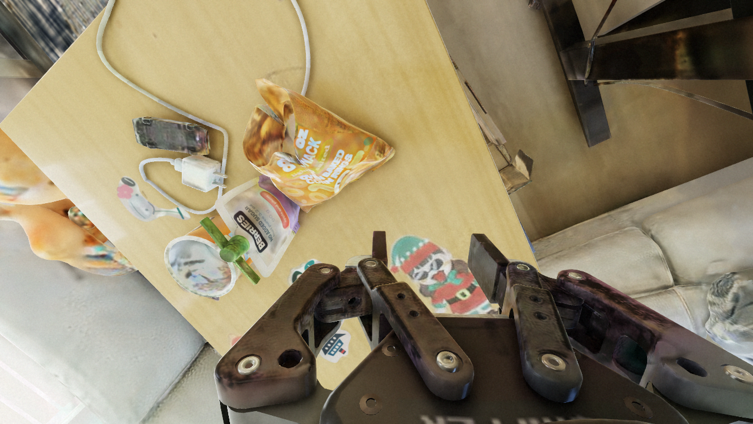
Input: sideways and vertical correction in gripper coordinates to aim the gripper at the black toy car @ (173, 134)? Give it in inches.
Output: 9.6 in to the left and 2.1 in up
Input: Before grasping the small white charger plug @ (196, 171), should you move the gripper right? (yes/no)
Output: no
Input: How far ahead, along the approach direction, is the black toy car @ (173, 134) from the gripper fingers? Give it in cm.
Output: 16.3 cm
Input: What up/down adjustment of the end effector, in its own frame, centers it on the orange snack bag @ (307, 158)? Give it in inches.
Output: 1.6 in up
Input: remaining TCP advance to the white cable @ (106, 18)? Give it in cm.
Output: 17.5 cm
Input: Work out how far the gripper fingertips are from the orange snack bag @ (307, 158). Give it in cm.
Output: 12.2 cm
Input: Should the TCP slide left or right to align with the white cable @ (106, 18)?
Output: left
